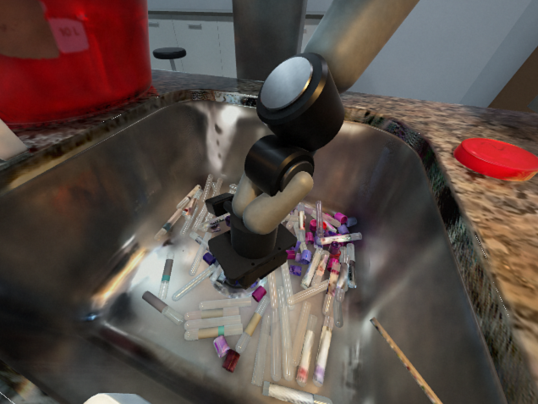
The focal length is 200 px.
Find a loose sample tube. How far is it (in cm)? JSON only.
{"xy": [347, 238], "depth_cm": 34.2}
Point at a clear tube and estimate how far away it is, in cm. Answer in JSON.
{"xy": [205, 321], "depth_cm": 27.1}
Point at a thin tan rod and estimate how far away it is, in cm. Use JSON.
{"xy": [381, 329], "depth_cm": 5.7}
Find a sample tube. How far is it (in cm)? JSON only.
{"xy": [311, 326], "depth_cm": 26.5}
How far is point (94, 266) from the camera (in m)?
0.292
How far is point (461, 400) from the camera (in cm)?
11.0
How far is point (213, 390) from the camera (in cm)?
22.7
